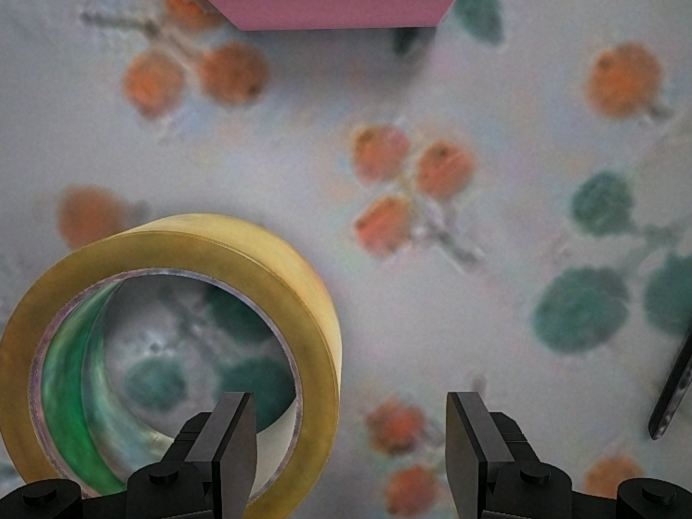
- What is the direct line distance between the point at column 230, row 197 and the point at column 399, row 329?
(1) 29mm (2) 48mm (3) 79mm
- (3)
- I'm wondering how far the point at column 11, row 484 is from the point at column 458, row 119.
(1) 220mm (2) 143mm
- (1)
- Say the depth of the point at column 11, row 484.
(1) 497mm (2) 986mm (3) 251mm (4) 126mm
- (3)
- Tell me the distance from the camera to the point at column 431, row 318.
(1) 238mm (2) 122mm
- (1)
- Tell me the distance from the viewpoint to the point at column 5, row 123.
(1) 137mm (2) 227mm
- (2)
